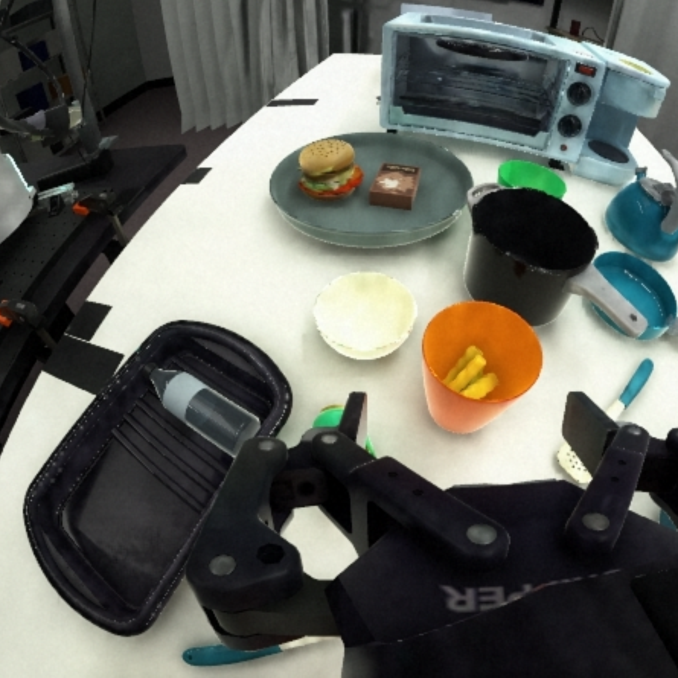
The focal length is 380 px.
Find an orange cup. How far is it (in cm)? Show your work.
Position in the image: (445, 346)
Edge pixels: (482, 302), (482, 426)
Span in the image = 426 - 302 = 124 px
Physical span ≈ 8.5 cm
Depth = focal length · physical span / span in the image = 380 · 8.5 / 124 = 26.0 cm
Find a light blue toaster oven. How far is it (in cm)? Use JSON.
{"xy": [444, 63], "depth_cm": 46.1}
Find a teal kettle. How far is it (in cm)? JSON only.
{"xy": [628, 211], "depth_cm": 42.3}
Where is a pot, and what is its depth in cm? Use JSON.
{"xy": [511, 246], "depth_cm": 40.1}
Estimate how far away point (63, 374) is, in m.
0.281
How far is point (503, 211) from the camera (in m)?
0.366
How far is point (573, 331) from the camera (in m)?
0.347
